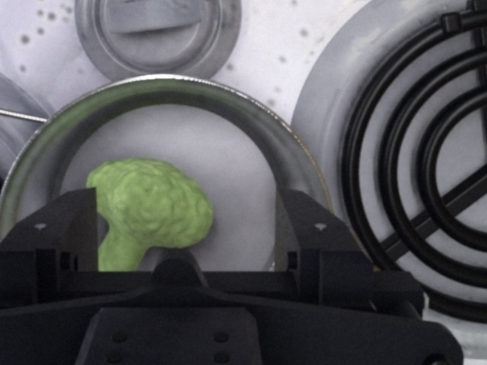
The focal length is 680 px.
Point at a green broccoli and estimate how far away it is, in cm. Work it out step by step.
Position in the image: (141, 219)
Opposite edges: (104, 218), (211, 202)
Size in the image = √((211 − 104)² + (218 − 202)²) = 108 px
Real size ≈ 3.3 cm
Depth = focal length × real size ÷ size in the image = 680 × 3.3 ÷ 108 = 20.8 cm
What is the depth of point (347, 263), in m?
0.13
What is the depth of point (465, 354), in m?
0.23
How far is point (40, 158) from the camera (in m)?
0.20
